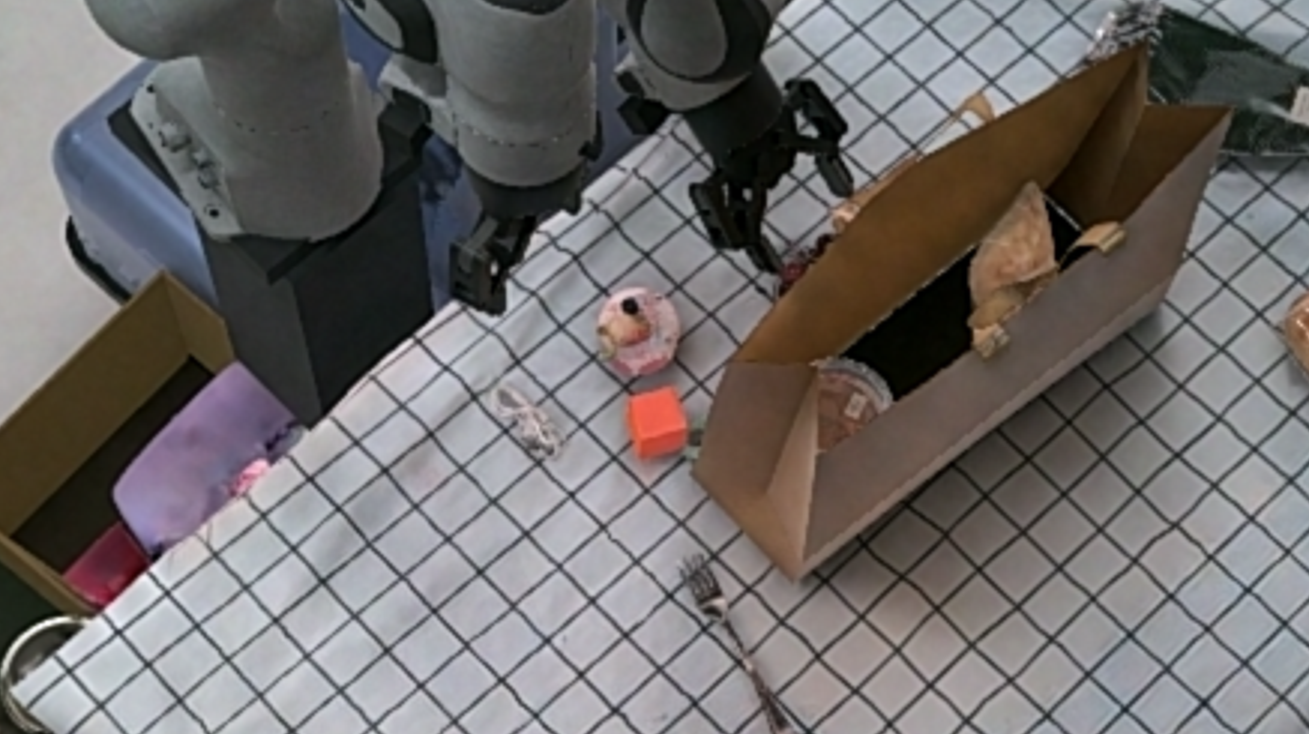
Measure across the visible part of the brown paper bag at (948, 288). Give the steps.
Real size ≈ 46.4 cm
Edge pixels: (696, 482), (1190, 104)
Size in pixels = √((1190 − 696)² + (482 − 104)²) = 622 px
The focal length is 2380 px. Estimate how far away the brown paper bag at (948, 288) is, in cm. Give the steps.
Depth = focal length × real size ÷ size in pixels = 2380 × 46.4 ÷ 622 = 177.5 cm
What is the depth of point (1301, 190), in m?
2.00
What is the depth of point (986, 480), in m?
1.90
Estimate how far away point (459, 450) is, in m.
1.90
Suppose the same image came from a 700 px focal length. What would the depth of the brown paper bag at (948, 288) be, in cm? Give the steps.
Depth = focal length × real size ÷ size in pixels = 700 × 46.4 ÷ 622 = 52.2 cm
